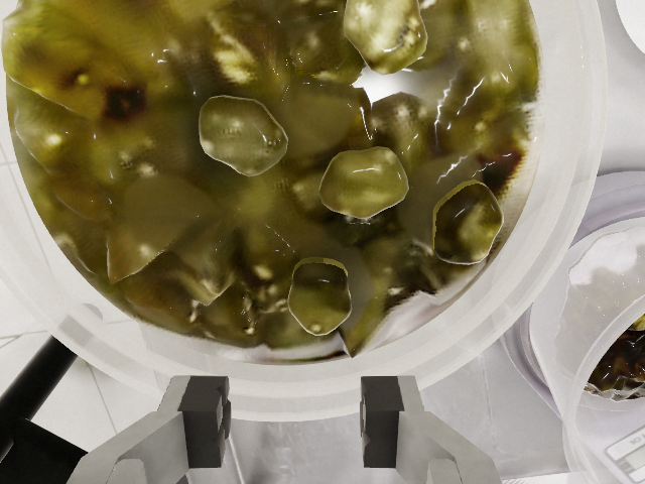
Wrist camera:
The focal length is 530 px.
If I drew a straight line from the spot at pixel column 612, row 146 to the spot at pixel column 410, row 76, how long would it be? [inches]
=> 8.6 inches
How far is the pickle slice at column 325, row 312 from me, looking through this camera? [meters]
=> 0.192 meters
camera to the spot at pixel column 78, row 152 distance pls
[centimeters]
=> 17.8 centimeters
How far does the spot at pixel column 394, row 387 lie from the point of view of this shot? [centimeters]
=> 13.7 centimeters
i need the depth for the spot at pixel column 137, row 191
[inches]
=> 7.3 inches
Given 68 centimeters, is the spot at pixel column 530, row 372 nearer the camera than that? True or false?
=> true
